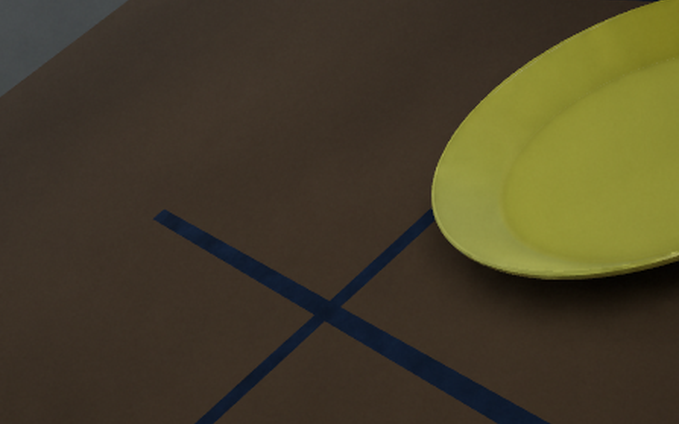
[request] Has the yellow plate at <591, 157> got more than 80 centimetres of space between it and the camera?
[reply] No
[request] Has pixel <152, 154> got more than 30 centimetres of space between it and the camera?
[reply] Yes
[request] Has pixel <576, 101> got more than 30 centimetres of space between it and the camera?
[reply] Yes
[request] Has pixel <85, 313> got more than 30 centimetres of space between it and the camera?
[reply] Yes
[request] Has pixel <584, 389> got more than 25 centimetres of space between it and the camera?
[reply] Yes
